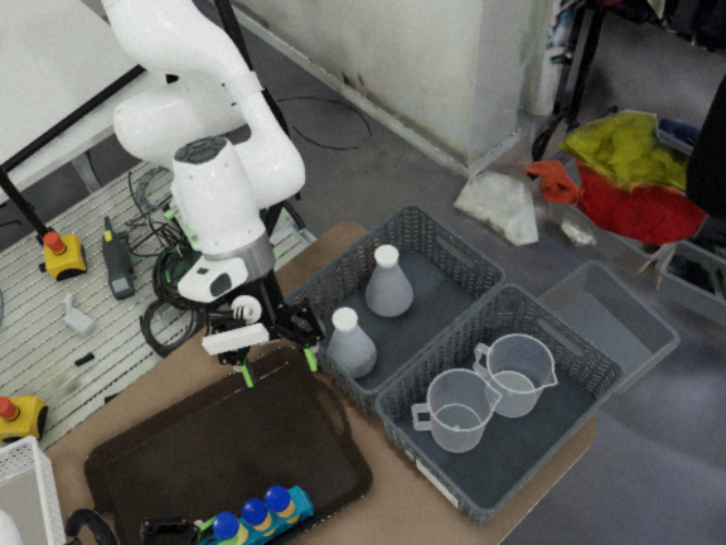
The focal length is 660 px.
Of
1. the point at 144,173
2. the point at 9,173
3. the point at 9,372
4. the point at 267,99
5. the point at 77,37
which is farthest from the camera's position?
the point at 77,37

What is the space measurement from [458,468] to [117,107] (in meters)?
0.817

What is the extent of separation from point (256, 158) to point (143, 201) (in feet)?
2.399

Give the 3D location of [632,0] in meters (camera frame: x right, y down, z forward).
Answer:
(0.792, -0.801, 1.994)

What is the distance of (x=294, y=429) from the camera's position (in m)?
1.066

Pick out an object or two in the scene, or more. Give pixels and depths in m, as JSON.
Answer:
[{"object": "white plastic basket", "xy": [46, 522], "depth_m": 0.937}, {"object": "grey plastic basket", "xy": [487, 482], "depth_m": 1.004}, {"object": "measuring jug", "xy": [460, 425], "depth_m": 1.050}, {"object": "emergency stop button", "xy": [20, 420], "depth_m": 1.190}]

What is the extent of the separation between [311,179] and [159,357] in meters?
1.355

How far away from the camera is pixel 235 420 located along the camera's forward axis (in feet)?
3.544

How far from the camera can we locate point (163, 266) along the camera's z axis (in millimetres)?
1426

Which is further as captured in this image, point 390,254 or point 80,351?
point 80,351

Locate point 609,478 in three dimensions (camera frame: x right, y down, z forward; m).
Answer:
(0.680, 0.570, 1.866)

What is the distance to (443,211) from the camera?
2.414 metres

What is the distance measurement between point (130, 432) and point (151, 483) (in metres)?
0.091

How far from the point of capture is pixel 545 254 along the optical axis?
2.283m

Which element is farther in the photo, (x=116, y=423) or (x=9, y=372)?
(x=9, y=372)

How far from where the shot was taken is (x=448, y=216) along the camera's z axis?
2.399 meters

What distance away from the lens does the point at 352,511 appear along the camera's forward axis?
995 mm

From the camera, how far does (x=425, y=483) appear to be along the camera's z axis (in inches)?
39.80
